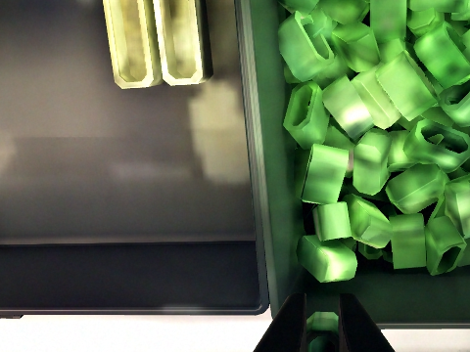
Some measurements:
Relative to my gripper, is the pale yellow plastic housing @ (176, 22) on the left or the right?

Left, no doubt.

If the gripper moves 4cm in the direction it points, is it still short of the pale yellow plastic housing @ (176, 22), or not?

yep

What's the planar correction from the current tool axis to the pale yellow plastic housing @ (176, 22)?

Move the gripper 4.0cm to the left and 4.0cm up.

